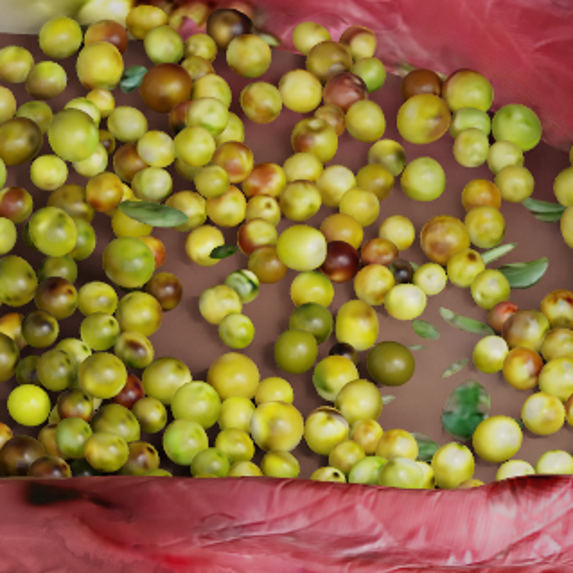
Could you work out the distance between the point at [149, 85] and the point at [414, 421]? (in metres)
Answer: 0.45m
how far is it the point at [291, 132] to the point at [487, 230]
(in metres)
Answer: 0.24m
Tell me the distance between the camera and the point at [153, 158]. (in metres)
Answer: 4.47m
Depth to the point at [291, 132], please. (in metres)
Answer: 4.56m
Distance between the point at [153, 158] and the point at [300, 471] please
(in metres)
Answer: 0.37m
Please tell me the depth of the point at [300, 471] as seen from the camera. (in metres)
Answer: 4.25m
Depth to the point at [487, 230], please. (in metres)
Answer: 4.41m
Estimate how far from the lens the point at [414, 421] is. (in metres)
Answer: 4.29m
